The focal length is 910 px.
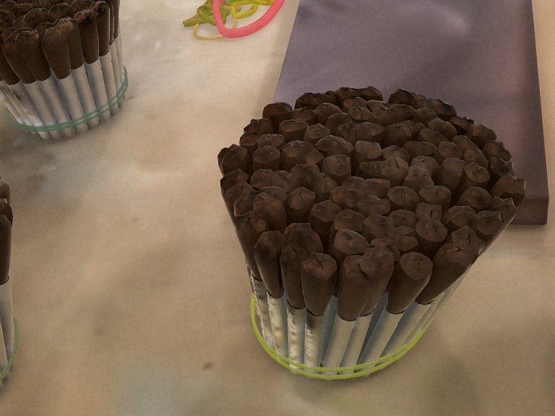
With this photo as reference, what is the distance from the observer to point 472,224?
0.23 metres

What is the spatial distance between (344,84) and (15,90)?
126 millimetres

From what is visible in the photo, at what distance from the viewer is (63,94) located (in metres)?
0.36

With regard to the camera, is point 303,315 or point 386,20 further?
point 386,20

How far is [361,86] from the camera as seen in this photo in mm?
349

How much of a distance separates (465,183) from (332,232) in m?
0.04

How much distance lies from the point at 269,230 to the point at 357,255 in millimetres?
27

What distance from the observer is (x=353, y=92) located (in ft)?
0.90

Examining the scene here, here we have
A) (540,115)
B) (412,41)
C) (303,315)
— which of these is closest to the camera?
(303,315)

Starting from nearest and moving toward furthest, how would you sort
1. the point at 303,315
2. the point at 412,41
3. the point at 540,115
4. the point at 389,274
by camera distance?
the point at 389,274, the point at 303,315, the point at 540,115, the point at 412,41

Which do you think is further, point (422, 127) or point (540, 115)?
point (540, 115)

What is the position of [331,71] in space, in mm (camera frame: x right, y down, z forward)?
(21, -54, 359)

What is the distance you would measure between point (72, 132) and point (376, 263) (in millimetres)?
194

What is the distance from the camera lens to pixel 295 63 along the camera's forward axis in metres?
0.37

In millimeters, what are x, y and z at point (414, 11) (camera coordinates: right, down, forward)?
(58, -83, 383)

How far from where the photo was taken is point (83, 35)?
13.01 inches

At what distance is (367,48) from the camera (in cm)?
36.7

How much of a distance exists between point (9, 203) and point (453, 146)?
0.13 metres

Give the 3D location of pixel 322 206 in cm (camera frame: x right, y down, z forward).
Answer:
(1.2, 0.0, 23.5)

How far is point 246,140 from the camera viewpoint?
26.1 cm

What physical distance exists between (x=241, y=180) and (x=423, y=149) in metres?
0.05

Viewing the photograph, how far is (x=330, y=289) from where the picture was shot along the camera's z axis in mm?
226

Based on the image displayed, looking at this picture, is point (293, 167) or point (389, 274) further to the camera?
point (293, 167)
